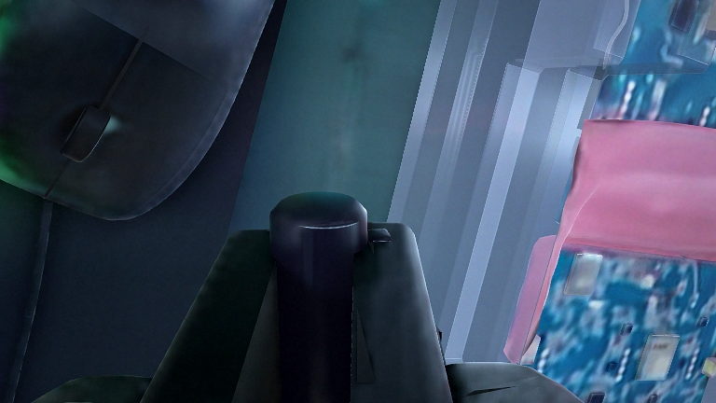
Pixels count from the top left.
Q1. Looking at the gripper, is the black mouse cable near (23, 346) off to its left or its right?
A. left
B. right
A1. A.

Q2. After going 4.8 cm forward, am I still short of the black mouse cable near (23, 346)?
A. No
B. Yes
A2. B.

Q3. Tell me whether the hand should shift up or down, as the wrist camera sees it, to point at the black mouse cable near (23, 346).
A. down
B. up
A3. A.

